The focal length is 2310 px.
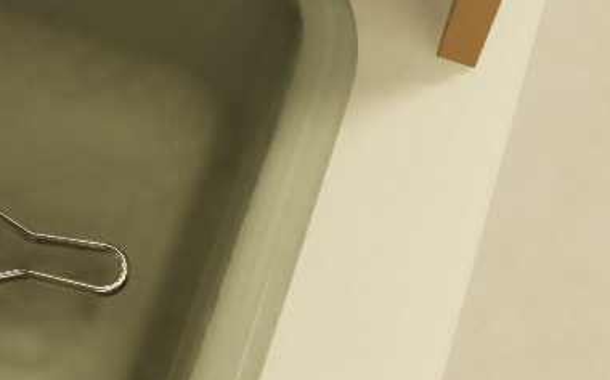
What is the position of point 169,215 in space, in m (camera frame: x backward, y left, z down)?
(-0.547, 0.032, 0.006)

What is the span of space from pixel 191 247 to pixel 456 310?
0.086 m

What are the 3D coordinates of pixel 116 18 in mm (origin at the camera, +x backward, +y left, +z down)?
(-542, 44, -40)

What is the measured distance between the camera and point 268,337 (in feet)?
1.507

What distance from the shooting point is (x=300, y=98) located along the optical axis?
487mm

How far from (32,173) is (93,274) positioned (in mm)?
30

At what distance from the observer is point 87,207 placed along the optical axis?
0.547m

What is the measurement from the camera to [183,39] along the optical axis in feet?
1.776

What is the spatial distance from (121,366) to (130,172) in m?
0.053

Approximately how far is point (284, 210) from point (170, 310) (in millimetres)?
65

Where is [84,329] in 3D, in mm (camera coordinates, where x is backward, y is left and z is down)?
(-530, 51, 32)

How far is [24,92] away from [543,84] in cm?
81.8

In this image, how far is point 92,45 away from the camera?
551 millimetres

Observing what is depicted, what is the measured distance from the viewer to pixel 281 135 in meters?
0.482

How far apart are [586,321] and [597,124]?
131 millimetres

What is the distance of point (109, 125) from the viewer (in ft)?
1.825

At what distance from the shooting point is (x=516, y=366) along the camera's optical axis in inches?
49.18

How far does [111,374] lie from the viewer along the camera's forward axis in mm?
523
